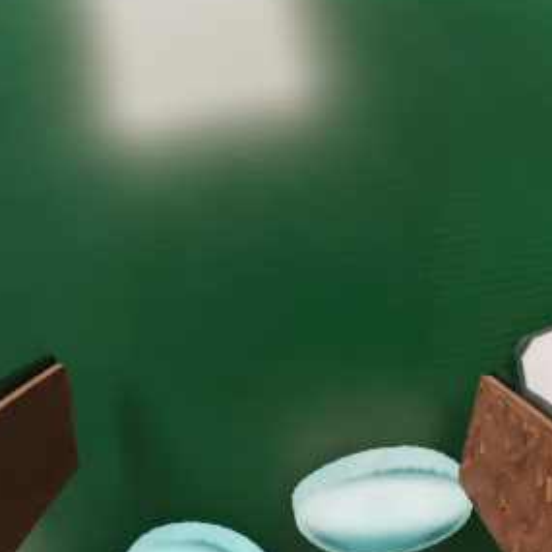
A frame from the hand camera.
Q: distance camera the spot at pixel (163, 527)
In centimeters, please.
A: 11.4 cm
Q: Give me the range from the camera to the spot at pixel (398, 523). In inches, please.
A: 4.4 in
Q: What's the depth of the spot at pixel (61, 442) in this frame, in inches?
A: 3.0 in
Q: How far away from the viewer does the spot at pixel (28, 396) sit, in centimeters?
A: 6.5 cm
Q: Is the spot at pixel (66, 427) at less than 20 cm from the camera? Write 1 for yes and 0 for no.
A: 1
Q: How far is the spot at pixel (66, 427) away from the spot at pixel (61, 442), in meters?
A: 0.004 m
